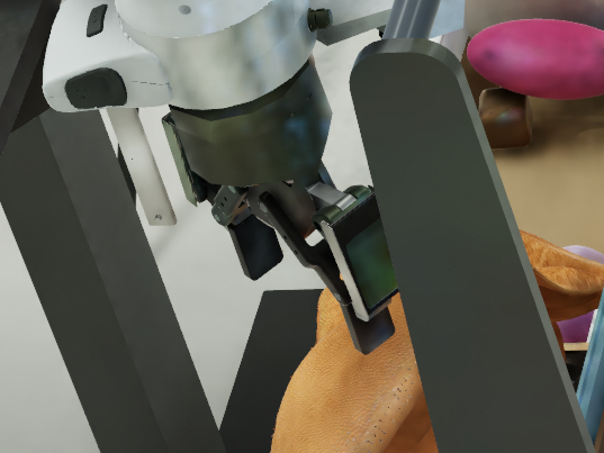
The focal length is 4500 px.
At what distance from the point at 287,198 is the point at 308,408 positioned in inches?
6.77

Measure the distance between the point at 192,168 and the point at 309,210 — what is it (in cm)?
6.1

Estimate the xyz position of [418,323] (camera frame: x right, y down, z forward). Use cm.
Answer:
(5.3, 4.4, 202.9)

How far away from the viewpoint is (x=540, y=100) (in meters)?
2.817

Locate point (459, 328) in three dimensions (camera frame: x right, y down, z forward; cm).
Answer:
(7.1, 4.6, 202.5)

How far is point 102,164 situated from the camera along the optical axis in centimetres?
297.4

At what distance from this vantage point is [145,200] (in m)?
2.785

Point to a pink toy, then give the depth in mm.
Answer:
(593, 53), 2753 mm

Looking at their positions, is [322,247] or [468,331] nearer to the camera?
[468,331]

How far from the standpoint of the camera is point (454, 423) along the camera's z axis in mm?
2070

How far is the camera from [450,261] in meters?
1.996

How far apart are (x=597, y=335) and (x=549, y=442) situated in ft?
0.722

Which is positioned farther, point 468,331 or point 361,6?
point 361,6

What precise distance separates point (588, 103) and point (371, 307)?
648mm

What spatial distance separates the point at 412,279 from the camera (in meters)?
2.010

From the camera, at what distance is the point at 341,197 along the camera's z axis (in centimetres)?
216.9

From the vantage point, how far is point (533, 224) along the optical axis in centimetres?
273.4

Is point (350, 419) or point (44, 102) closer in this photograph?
point (350, 419)
